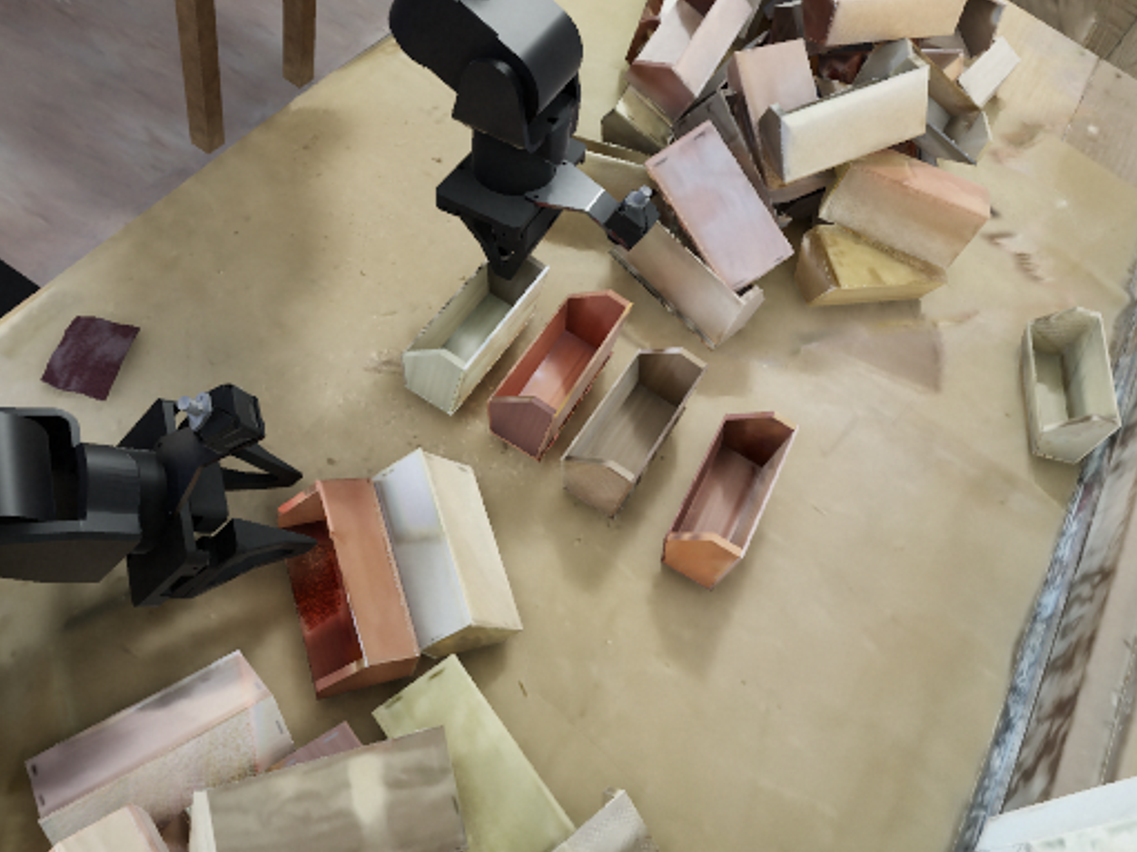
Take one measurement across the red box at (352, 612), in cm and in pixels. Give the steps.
Actual span ≈ 12.9 cm
Endpoints: (319, 480), (370, 684)
Span in the image = √((370 - 319)² + (684 - 480)²) = 210 px
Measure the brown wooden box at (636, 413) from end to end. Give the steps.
Actual span ≈ 13.5 cm
Endpoints: (581, 500), (680, 347)
Span in the image = √((680 - 581)² + (500 - 347)²) = 182 px
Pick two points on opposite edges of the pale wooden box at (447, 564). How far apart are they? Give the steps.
Actual span ≈ 13.1 cm
Endpoints: (412, 451), (473, 647)
Span in the image = √((473 - 412)² + (647 - 451)²) = 205 px
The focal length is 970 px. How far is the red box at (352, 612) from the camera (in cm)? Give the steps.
Depth = focal length × actual span / span in the image = 970 × 12.9 / 210 = 59.6 cm
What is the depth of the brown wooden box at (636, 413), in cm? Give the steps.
Depth = focal length × actual span / span in the image = 970 × 13.5 / 182 = 72.0 cm
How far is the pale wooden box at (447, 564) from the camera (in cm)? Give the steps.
Depth = focal length × actual span / span in the image = 970 × 13.1 / 205 = 62.0 cm
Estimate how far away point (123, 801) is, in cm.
49.4
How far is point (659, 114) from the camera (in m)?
0.86
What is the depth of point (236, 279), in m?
0.72
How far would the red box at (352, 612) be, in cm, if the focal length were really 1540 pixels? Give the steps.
Depth = focal length × actual span / span in the image = 1540 × 12.9 / 210 = 94.6 cm
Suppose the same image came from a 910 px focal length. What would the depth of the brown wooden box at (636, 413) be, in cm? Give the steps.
Depth = focal length × actual span / span in the image = 910 × 13.5 / 182 = 67.5 cm
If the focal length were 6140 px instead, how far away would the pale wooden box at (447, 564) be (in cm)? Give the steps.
Depth = focal length × actual span / span in the image = 6140 × 13.1 / 205 = 392.4 cm
